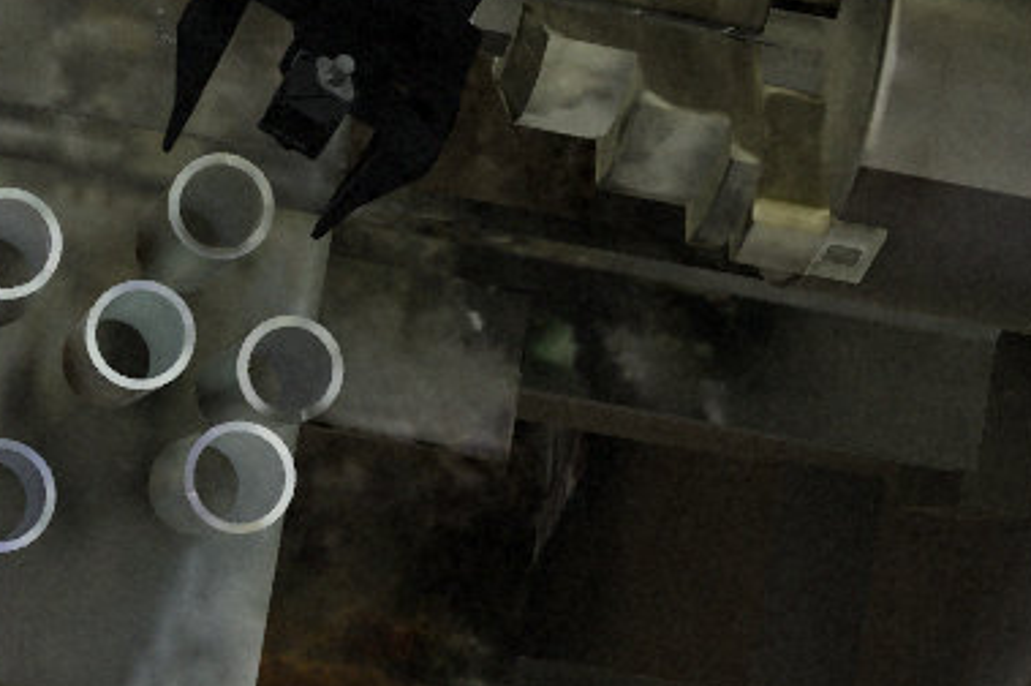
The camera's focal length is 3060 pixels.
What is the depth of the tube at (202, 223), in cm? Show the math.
Physical size ≈ 4.2 cm
Edge pixels: (167, 188), (239, 259)
Size in the image = √((239 − 167)² + (259 − 188)²) = 101 px
Distance from the camera = focal length × physical size / size in the image = 3060 × 4.2 / 101 = 127.2 cm
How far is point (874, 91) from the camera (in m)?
1.286
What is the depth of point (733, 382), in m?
1.531
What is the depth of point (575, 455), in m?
2.318
